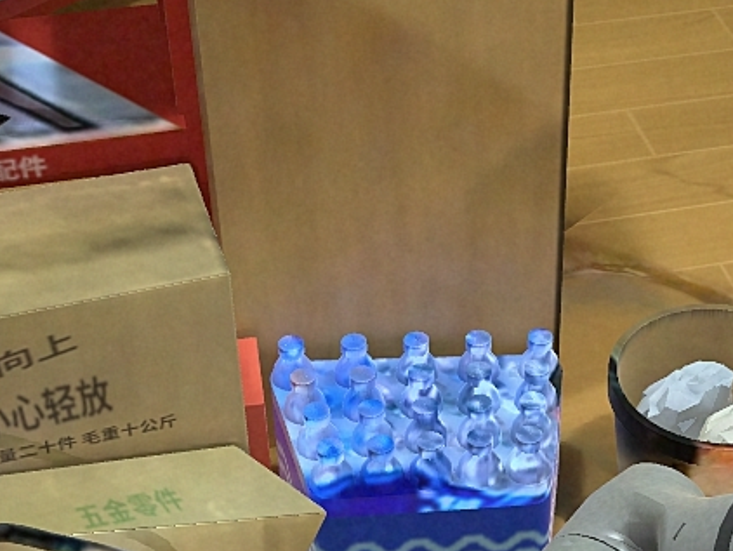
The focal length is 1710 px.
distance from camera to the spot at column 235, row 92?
1.93 m from the camera.
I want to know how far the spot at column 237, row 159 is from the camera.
It's about 1.98 m away.
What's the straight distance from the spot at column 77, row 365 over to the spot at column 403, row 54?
Roughly 0.50 m.
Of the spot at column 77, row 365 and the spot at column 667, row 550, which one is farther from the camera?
The spot at column 77, row 365, by depth.
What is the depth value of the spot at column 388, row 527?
The spot at column 388, row 527 sits about 1.98 m away.
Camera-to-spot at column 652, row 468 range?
I'd say 1.36 m.
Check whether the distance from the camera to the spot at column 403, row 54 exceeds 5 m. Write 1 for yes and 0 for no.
0
